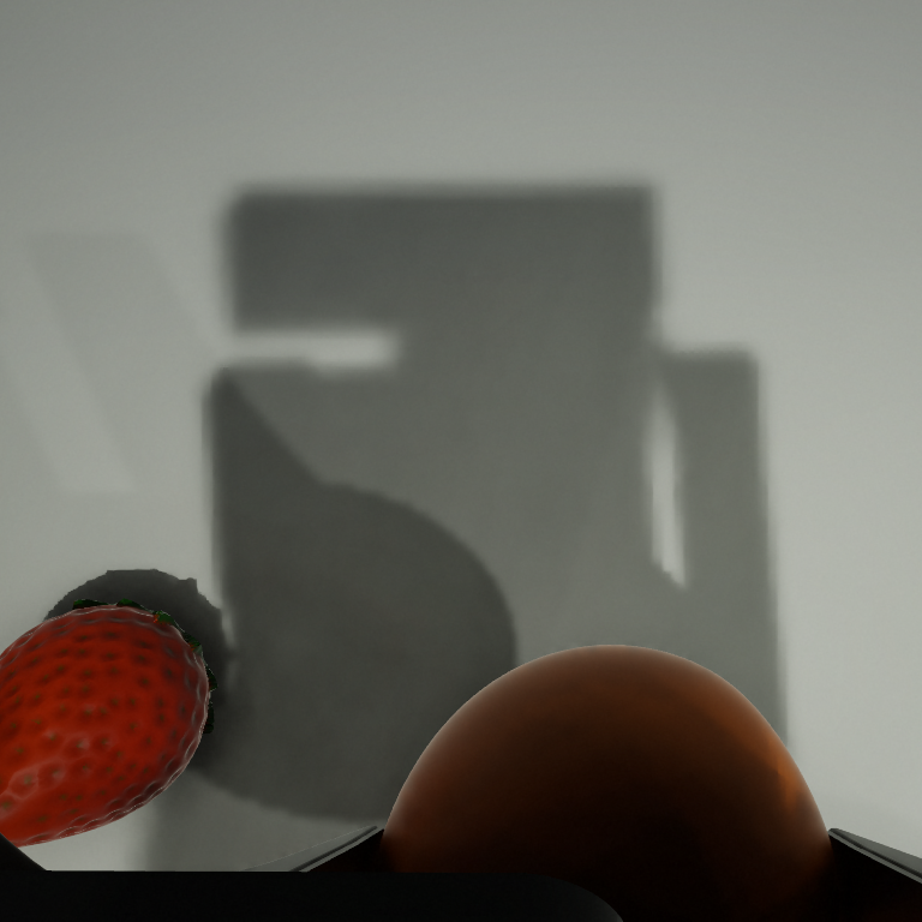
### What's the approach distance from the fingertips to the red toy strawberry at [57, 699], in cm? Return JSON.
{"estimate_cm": 2.4}

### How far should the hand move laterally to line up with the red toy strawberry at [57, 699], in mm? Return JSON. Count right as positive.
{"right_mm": -99}

